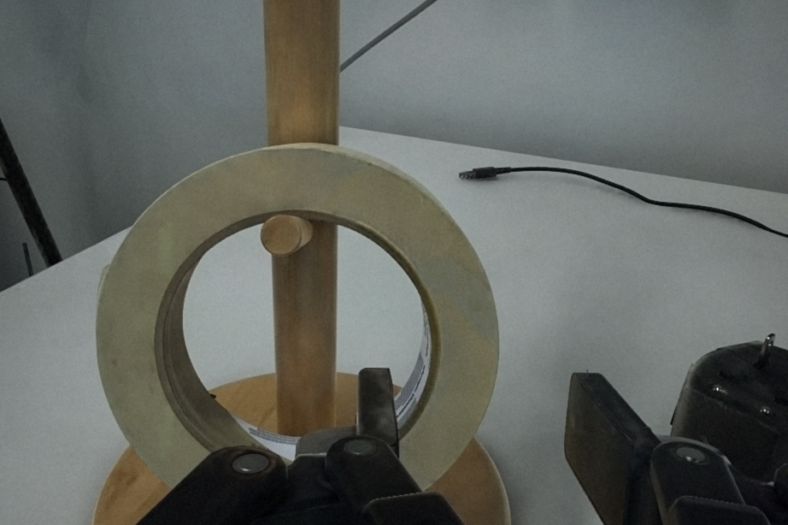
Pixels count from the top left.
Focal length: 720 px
**Question:** how far ahead along the gripper direction is pixel (36, 472)
[A] 0.42 m
[B] 0.12 m
[C] 0.07 m
[D] 0.23 m
**Answer:** B

**Question:** How far is pixel (323, 378) from the end of the gripper fingers?
[A] 0.02 m
[B] 0.10 m
[C] 0.21 m
[D] 0.04 m
**Answer:** B

**Question:** how far sideways is pixel (652, 374) from the tool tip
[A] 0.13 m to the left
[B] 0.13 m to the right
**Answer:** B

**Question:** which way to nudge the arm for pixel (36, 472), left or right
[A] right
[B] left
**Answer:** B

**Question:** What distance along the pointing axis separates the jaws from pixel (652, 374)?
[A] 0.10 m
[B] 0.20 m
[C] 0.40 m
**Answer:** B

